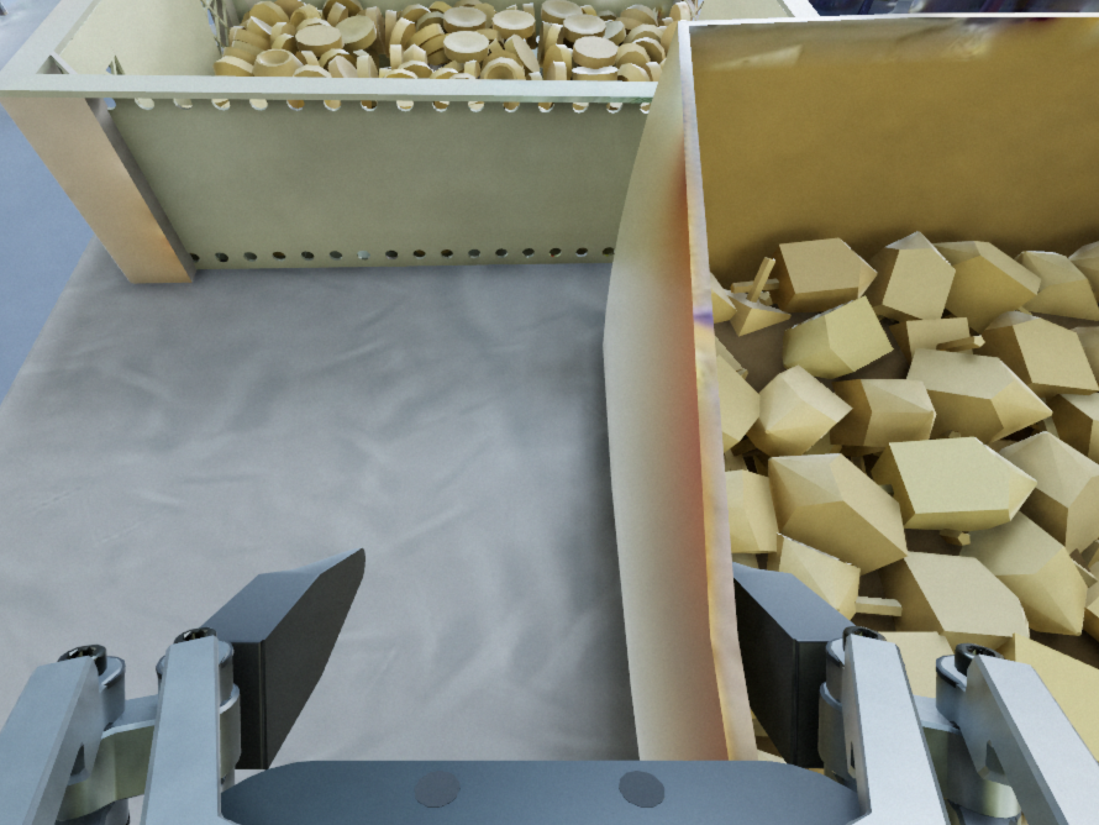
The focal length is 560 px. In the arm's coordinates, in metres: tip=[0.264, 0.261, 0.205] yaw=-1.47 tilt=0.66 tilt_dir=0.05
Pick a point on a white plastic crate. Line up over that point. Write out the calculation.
White plastic crate: pixel (252, 159)
Going straight down, the gripper lands at: (506, 634)
Error right in the picture ≈ -0.148 m
Error up in the picture ≈ 0.231 m
Picture right, in the arm's axes = (cos(yaw), sin(yaw)) = (cos(-1.47), sin(-1.47)) = (0.101, -0.995)
Picture up, in the arm's axes = (-sin(yaw), cos(yaw)) = (0.995, 0.101)
Move = error right × picture right + error up × picture up = -0.148 × (0.101, -0.995) + 0.231 × (0.995, 0.101) = (0.215, 0.171) m
Target = tip + move = (0.264, 0.261) + (0.215, 0.171) = (0.479, 0.432) m
Distance to move = √(0.215² + 0.171²) = 0.275 m
Lined up before moving (within 0.02 m)? 0.275 ≥ 0.02, so no
